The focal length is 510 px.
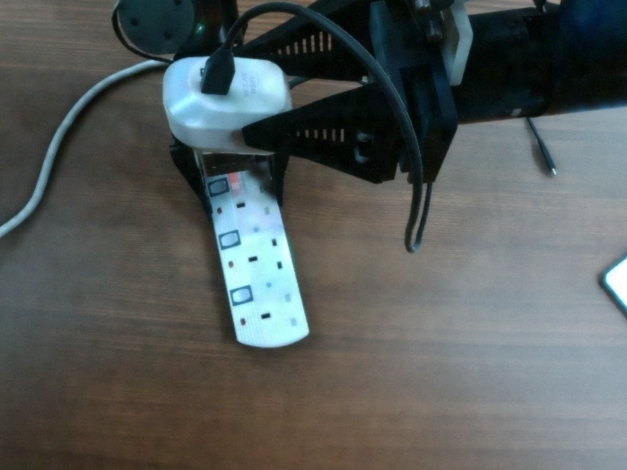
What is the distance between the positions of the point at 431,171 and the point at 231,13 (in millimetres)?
252

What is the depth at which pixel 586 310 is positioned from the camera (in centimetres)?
53.0

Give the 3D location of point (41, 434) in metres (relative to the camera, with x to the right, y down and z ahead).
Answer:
(-0.237, 0.173, 0.446)

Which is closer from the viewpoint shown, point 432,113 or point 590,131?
point 432,113

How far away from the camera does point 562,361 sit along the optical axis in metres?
0.514

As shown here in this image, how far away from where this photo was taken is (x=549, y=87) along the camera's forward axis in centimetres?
26.4

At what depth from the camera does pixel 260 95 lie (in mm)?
268

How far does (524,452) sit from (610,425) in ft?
0.291

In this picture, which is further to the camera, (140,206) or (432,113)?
(140,206)

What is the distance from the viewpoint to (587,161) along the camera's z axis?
57.2 centimetres

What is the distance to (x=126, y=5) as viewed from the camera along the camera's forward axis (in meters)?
0.348

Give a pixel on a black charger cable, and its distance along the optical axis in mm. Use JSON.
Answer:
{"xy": [306, 14], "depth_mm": 173}

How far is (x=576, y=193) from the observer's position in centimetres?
56.1

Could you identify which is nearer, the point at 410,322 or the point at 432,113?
the point at 432,113

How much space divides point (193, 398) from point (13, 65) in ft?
1.297

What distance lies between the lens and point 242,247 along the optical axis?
48.0cm

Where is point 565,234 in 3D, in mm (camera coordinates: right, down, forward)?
(260, -2, 548)

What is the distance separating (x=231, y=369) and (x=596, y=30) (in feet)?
1.264
